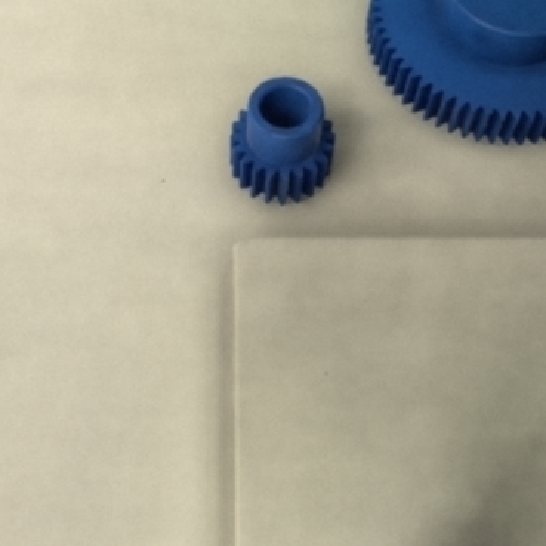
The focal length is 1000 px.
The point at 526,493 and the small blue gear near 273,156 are 8.3 cm apart.
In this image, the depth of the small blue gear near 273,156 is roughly 20.9 cm.
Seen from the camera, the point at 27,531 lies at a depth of 18.4 cm.
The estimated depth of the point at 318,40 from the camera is 24.1 cm.
